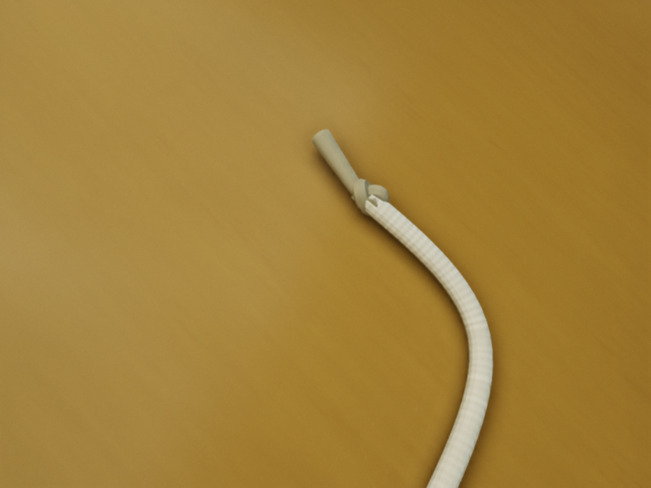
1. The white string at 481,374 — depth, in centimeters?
11 centimetres
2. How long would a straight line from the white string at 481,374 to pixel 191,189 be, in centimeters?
9 centimetres
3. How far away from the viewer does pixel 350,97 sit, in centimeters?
14 centimetres
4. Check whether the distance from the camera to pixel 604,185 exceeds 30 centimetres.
no
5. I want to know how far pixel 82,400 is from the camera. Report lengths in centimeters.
9 centimetres
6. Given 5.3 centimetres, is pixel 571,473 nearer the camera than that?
no
